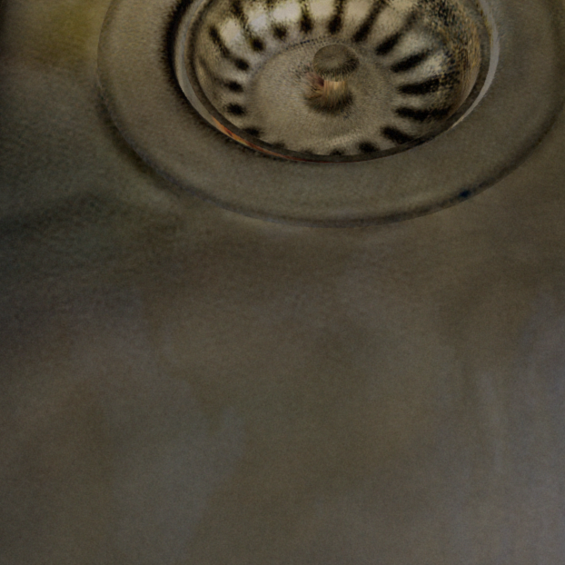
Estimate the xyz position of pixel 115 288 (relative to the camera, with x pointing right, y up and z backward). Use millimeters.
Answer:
(-34, -1, -164)

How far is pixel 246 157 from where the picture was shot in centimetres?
17.9

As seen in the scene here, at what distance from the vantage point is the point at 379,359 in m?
0.153

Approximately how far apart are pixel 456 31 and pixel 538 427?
0.115 m

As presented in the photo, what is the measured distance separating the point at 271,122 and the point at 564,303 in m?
0.097

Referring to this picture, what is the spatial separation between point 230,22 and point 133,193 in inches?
2.79

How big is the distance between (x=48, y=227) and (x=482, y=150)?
0.096 meters

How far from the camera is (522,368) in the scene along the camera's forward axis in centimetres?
15.0

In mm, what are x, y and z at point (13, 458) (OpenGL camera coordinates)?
(-48, -31, -147)

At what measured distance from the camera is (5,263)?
16.8cm

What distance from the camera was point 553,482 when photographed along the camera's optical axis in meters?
0.139

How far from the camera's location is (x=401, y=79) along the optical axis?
0.729 feet

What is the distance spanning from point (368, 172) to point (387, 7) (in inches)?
3.01

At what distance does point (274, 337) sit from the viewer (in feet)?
0.513

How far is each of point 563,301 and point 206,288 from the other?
0.233 feet

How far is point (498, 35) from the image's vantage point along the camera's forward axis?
0.196 meters

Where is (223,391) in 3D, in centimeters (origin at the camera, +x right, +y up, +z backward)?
(-1.1, -2.0, -15.1)

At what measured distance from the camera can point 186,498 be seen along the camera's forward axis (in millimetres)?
142
